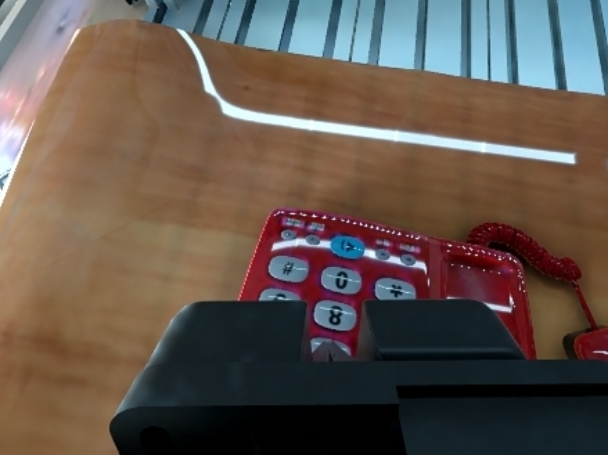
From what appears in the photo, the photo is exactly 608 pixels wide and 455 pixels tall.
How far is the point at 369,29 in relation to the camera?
0.26m

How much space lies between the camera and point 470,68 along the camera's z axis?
248 mm

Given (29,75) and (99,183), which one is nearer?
(99,183)

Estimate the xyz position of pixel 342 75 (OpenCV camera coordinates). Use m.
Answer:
(0.034, -0.131, 0.251)

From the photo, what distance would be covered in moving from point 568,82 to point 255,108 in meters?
0.27

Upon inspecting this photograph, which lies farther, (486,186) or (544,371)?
(486,186)

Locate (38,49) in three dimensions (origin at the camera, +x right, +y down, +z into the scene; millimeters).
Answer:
(-1012, -693, 1192)

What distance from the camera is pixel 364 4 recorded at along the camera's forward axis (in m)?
0.27

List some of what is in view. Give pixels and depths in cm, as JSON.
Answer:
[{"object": "red coiled telephone cord", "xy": [525, 249], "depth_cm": 20.4}]

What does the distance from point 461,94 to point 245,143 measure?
182 millimetres

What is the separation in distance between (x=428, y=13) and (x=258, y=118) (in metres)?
0.19

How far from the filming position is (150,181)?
0.24 metres

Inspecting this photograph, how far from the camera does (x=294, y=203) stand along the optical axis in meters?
0.23

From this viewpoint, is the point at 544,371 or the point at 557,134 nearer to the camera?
the point at 544,371

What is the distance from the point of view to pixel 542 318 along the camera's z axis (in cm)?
20.7

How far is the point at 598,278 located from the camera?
0.21 metres

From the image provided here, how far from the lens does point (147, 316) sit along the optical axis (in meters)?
0.22

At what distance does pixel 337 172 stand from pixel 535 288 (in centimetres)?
15.7
